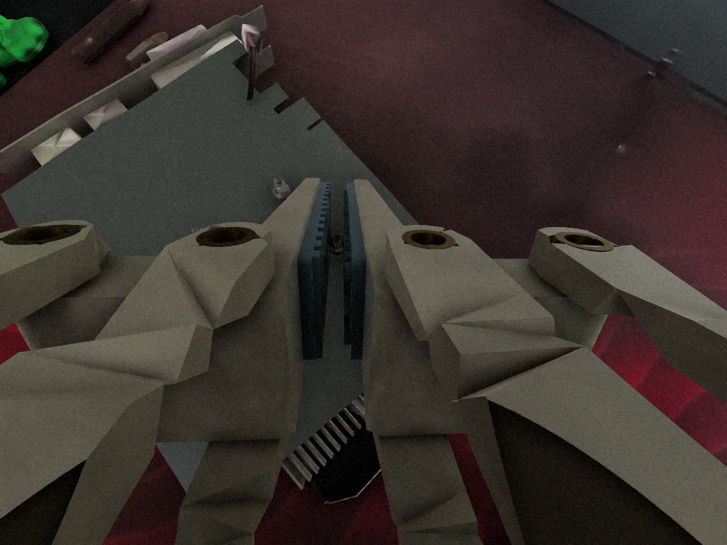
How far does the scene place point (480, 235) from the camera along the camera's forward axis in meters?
0.161

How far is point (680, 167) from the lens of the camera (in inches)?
7.06

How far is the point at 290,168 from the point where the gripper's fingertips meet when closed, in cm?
3.9

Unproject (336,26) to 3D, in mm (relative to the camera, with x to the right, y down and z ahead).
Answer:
(-16, -144, 185)

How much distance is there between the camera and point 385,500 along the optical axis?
0.131 m

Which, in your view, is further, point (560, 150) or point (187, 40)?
point (560, 150)

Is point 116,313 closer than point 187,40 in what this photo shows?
Yes

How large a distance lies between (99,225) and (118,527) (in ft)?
0.379

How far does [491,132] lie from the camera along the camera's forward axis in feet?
0.576

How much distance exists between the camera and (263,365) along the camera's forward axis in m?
0.036

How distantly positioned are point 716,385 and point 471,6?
0.249m

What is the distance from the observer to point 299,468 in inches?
4.31

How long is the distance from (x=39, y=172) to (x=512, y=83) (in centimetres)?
22.8

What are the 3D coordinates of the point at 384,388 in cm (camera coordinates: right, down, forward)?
(0.3, 1.4, 3.9)

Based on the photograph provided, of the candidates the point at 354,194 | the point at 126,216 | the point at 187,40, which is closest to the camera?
the point at 354,194

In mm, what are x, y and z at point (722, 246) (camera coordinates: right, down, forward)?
(192, -14, 170)

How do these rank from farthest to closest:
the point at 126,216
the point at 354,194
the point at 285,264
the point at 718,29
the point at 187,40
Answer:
the point at 718,29
the point at 187,40
the point at 126,216
the point at 354,194
the point at 285,264

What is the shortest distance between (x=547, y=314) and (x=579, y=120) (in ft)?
0.702

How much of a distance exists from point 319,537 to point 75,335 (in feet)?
0.448

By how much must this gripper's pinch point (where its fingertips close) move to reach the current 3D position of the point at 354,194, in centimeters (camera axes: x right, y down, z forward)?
(0.6, -0.2, -1.6)

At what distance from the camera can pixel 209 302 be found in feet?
0.080

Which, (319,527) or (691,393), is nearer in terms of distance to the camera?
(319,527)

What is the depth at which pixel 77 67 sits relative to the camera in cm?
16.6

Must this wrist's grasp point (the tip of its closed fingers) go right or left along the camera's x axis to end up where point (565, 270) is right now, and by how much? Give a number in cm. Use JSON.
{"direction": "right", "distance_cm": 2.9}

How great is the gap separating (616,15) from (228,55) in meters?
0.247

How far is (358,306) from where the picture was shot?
0.158 feet

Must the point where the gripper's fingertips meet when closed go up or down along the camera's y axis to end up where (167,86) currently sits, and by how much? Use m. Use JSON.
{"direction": "up", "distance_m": 0.056}
